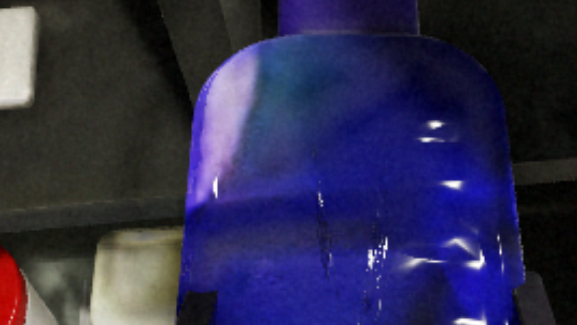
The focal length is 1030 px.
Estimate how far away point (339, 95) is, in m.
0.226
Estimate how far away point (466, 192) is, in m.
0.215
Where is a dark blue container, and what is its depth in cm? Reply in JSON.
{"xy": [343, 160], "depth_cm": 21.7}
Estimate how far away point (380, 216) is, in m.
0.210
